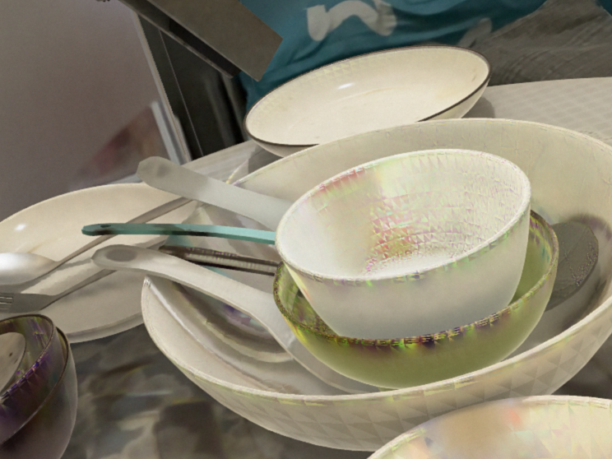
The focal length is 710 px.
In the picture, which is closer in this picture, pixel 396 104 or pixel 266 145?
pixel 266 145

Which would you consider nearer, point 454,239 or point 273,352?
point 454,239

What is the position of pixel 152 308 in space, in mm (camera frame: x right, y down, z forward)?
(-70, 36, 323)

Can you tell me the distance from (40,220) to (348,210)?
352 mm

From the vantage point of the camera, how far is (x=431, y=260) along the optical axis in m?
0.326

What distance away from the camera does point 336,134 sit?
0.594 meters

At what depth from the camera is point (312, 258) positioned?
31.6cm

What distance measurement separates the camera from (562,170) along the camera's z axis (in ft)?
1.205

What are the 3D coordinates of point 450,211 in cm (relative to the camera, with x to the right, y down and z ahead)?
(6.5, -0.8, 32.8)

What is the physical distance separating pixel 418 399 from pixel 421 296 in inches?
1.39

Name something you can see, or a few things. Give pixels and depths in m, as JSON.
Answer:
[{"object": "teal plastic ladle", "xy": [228, 234], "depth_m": 0.365}, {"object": "white rice paddle", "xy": [224, 197], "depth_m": 0.397}]

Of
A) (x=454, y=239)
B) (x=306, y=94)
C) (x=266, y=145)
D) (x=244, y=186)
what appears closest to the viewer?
(x=454, y=239)

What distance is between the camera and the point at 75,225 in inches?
22.87

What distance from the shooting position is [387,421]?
243 mm

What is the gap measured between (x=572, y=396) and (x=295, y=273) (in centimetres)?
10.3

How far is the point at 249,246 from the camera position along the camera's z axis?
0.410 m

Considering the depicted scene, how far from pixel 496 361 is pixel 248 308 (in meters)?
0.121

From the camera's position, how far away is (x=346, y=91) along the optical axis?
2.196 ft
